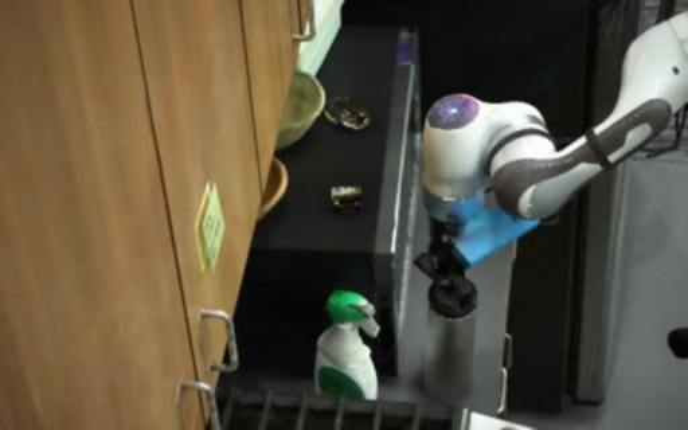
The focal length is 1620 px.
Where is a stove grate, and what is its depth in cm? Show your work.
Pixel: (429, 415)
Edges: (224, 407), (463, 407)
Apparent span = 463 − 224 = 239 px
Real span ≈ 36.6 cm
Depth = focal length × real span / apparent span = 1620 × 36.6 / 239 = 248.1 cm
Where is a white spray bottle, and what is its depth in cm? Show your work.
Pixel: (340, 375)
Edges: (316, 362), (372, 362)
Apparent span = 372 − 316 = 56 px
Real span ≈ 8.7 cm
Depth = focal length × real span / apparent span = 1620 × 8.7 / 56 = 251.7 cm
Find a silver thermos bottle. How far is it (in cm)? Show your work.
Pixel: (450, 332)
Edges: (426, 351), (472, 353)
Apparent span = √((472 − 426)² + (353 − 351)²) = 46 px
Real span ≈ 7.3 cm
Depth = focal length × real span / apparent span = 1620 × 7.3 / 46 = 257.1 cm
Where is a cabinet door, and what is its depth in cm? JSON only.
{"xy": [202, 53], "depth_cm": 179.8}
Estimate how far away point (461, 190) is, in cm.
224.8
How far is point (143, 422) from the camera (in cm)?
164.0
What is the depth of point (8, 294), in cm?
120.5
